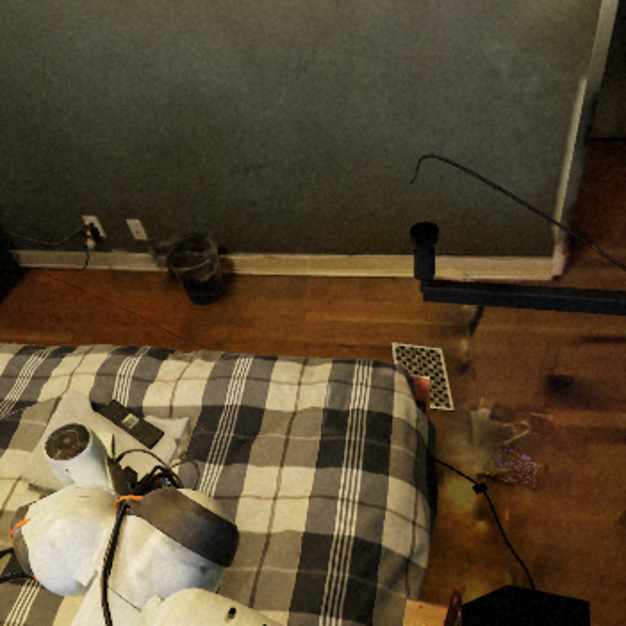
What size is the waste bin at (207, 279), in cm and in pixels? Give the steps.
True span ≈ 30.7 cm
Edge pixels: (189, 237), (200, 304)
Span in pixels = √((200 - 189)² + (304 - 237)²) = 68 px
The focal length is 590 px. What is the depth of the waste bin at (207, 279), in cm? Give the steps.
Distance = focal length · true span / span in pixels = 590 · 30.7 / 68 = 266.4 cm
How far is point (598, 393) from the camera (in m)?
2.019
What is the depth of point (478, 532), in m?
1.763
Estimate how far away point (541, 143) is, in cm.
204.6
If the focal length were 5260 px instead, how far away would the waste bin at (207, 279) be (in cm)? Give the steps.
Distance = focal length · true span / span in pixels = 5260 · 30.7 / 68 = 2374.7 cm
